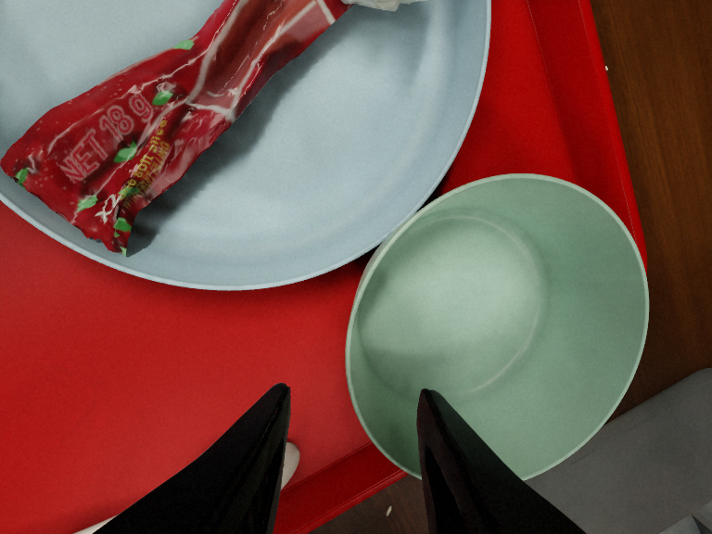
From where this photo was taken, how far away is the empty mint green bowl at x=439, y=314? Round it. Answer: 17 centimetres
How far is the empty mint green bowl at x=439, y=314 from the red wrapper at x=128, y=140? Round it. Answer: 14 centimetres
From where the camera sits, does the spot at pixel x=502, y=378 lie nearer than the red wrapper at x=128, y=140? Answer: No
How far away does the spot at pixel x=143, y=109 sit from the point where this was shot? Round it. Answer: 11 centimetres
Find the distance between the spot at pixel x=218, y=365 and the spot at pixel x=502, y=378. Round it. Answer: 14 centimetres
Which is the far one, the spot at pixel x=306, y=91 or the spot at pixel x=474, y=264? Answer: The spot at pixel x=474, y=264
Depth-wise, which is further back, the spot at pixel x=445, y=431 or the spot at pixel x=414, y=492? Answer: The spot at pixel x=414, y=492
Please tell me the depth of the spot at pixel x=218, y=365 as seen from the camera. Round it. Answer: 15 centimetres
